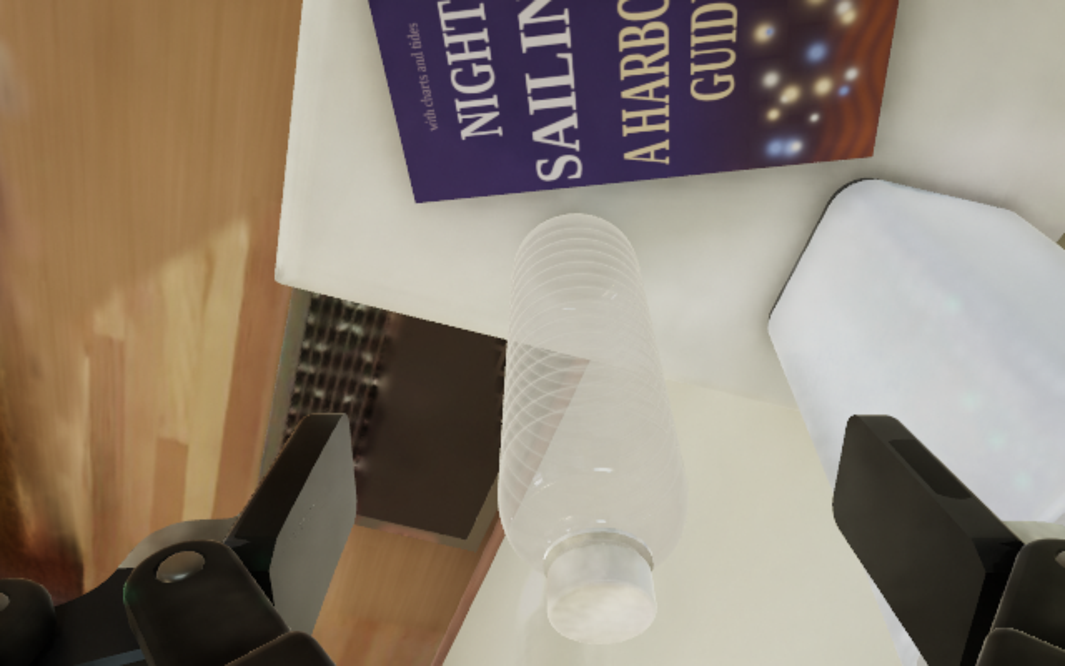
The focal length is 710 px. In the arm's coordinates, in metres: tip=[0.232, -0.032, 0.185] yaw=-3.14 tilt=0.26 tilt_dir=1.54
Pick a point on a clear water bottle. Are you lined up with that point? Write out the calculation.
Clear water bottle: pixel (571, 480)
Spot straight below the gripper: (564, 117)
Error right in the picture ≈ -0.001 m
Error up in the picture ≈ -0.055 m
Picture right, in the arm's axes = (cos(yaw), sin(yaw)) = (cos(-3.14), sin(-3.14)) = (-1.000, -0.002)
Picture up, in the arm's axes = (-sin(yaw), cos(yaw)) = (0.002, -1.000)
Move = error right × picture right + error up × picture up = -0.001 × (-1.000, -0.002) + (-0.055) × (0.002, -1.000) = (0.001, 0.055) m
Target = tip + move = (0.232, -0.032) + (0.001, 0.055) = (0.233, 0.023) m
Distance to move = √(0.001² + 0.055²) = 0.055 m
Lined up (within 0.02 m)? 0.055 ≥ 0.02, so no
